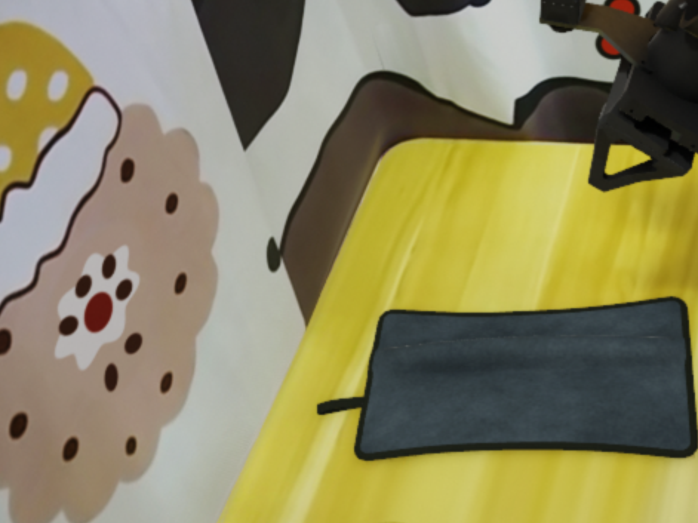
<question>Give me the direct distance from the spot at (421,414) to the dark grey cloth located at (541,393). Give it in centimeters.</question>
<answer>9.9 centimetres</answer>
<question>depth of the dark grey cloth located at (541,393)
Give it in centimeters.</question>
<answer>79.0 centimetres</answer>
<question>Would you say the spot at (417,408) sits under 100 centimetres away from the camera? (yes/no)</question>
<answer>yes</answer>
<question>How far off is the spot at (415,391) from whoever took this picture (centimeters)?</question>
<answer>82.5 centimetres</answer>
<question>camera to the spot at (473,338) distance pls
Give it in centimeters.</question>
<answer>84.7 centimetres</answer>
